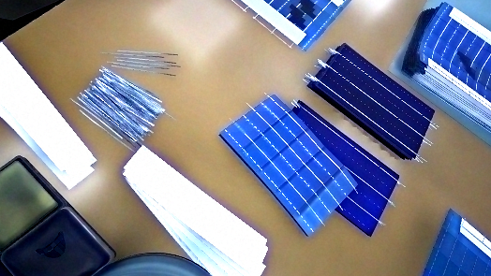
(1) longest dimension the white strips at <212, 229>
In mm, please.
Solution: 180 millimeters
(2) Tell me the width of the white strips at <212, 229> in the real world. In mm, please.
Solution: 34 millimeters
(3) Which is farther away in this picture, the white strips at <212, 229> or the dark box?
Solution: The white strips
